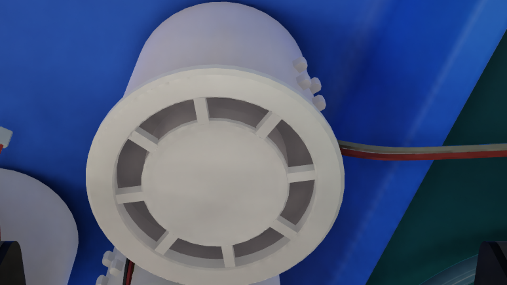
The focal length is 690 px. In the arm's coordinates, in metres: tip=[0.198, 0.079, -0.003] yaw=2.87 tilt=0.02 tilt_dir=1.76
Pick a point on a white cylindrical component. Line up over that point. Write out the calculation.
White cylindrical component: pixel (255, 141)
Going straight down, the gripper lands at: (248, 201)
Offset right in the image ≈ 0.002 m
Offset up in the image ≈ 0.015 m
Image right, in the arm's axes = (cos(yaw), sin(yaw)) = (cos(2.87), sin(2.87)) = (-0.963, 0.268)
Image up, in the arm's axes = (-sin(yaw), cos(yaw)) = (-0.268, -0.963)
Move = offset right · image right + offset up · image up = 0.002 · (-0.963, 0.268) + 0.015 · (-0.268, -0.963) = (-0.006, -0.014) m
New position = tip + move = (0.198, 0.079) + (-0.006, -0.014) = (0.192, 0.065) m
Distance to move = √((-0.006)² + (-0.014)²) = 0.015 m
Lined up to begin with (within 0.02 m)? 0.015 < 0.02, so yes
